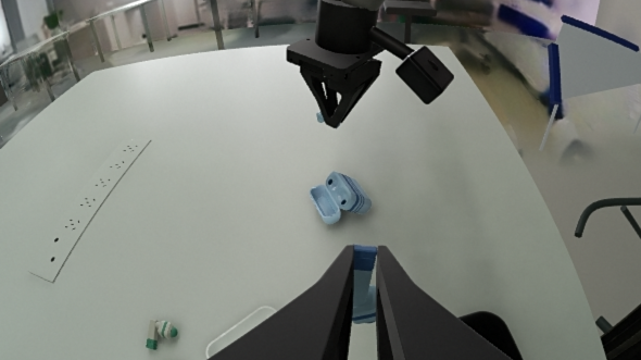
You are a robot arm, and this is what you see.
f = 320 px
Q1. How far away does the light blue earbud case at column 328, row 205 sit from the point where this was shot? I need it in cm. Answer in a sentence.
A1. The depth of the light blue earbud case at column 328, row 205 is 32.8 cm.

Q2. Which side would I find the light blue earbud case at column 328, row 205 on relative to my fingers, left or right? Answer in a sentence.
A2. In the photo, the light blue earbud case at column 328, row 205 is found to the left of the gripper.

